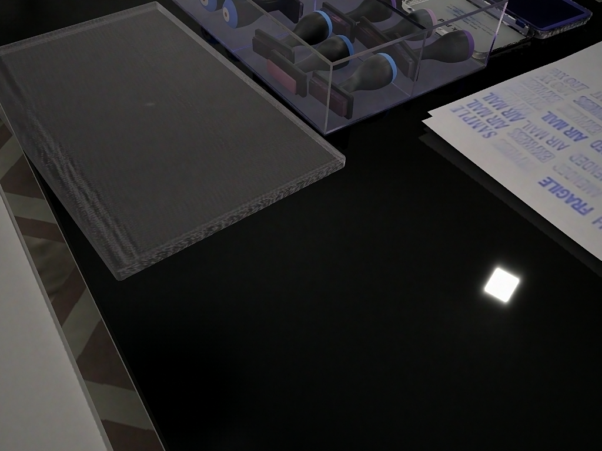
the point at (582, 17) distance from lens:
50.9 centimeters
distant one of the clear plastic lid near (177, 149), the point at (313, 330):
the clear plastic lid near (177, 149)
depth of the point at (60, 218):
33.7 centimeters
